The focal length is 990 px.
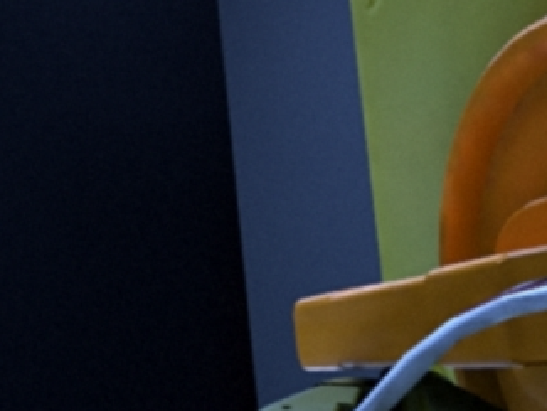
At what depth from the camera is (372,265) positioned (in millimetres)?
2028

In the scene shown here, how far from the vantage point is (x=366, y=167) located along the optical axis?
6.683 feet

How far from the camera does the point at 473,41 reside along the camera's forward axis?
0.196 m

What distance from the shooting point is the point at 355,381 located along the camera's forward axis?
0.150 meters

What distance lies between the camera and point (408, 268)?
23.3 cm

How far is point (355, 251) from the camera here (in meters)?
2.060

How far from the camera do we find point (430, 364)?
2.83 inches

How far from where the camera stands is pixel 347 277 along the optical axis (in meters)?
2.079

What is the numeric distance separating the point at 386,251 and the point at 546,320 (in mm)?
137

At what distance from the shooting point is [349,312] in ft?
0.495

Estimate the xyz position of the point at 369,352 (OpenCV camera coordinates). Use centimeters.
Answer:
(1.4, 2.1, 14.5)

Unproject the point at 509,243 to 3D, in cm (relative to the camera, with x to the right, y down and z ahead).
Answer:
(3.9, 0.6, 16.3)

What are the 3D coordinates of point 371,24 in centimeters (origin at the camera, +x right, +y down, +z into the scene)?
(2.4, -4.5, 24.3)
